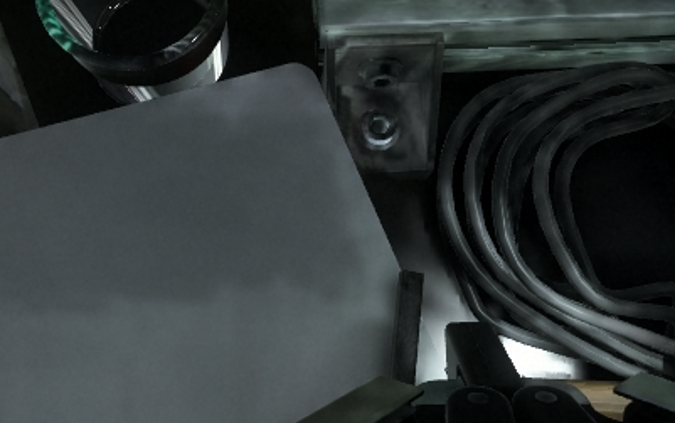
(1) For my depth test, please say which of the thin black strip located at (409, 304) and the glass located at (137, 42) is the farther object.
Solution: The glass
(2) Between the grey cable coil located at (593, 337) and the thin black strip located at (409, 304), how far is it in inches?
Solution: 2.9 inches
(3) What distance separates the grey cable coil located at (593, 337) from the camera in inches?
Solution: 9.0 inches
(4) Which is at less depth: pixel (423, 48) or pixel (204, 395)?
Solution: Pixel (204, 395)
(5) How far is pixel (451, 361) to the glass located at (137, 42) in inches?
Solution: 7.0 inches
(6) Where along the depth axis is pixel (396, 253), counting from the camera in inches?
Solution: 9.8 inches
